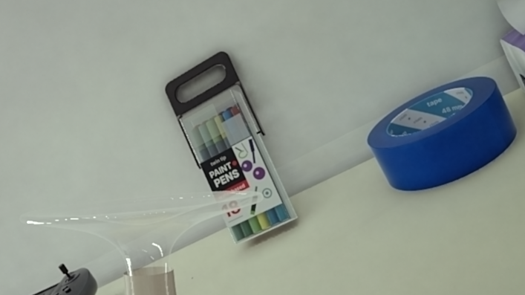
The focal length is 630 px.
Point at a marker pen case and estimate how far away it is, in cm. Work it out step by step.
Pixel: (246, 157)
Opposite edges: (193, 67), (268, 231)
Span in pixels = sqrt((268 - 193)^2 + (231 - 67)^2) = 180 px
Real span: about 19.7 cm
Distance = focal length * real span / span in pixels = 630 * 19.7 / 180 = 69.0 cm
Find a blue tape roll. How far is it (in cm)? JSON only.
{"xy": [442, 122], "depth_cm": 54.3}
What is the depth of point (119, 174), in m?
0.778
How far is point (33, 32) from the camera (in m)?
0.722
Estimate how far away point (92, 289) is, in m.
0.714
